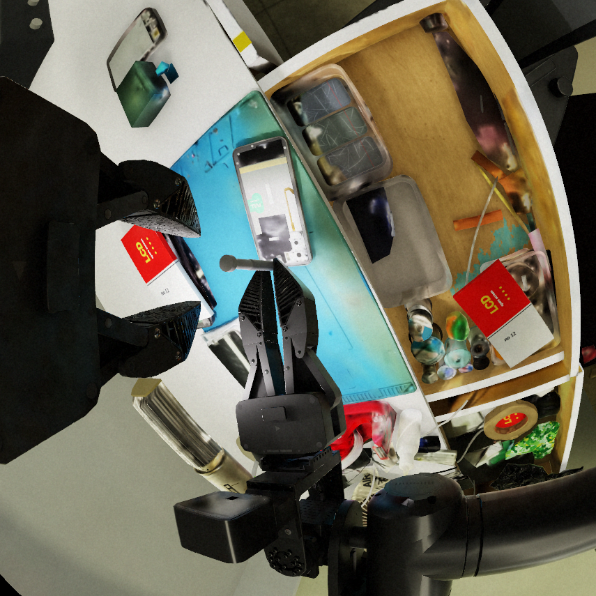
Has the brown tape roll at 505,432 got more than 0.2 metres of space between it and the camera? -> Yes.
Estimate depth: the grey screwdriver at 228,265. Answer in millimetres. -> Looks like 212 millimetres.
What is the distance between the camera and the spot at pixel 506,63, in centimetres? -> 16.9 centimetres or so.
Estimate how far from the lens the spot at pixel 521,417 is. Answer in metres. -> Around 0.470 metres.
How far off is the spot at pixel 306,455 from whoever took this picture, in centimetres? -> About 21.3 centimetres.
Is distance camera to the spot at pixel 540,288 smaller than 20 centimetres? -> No.
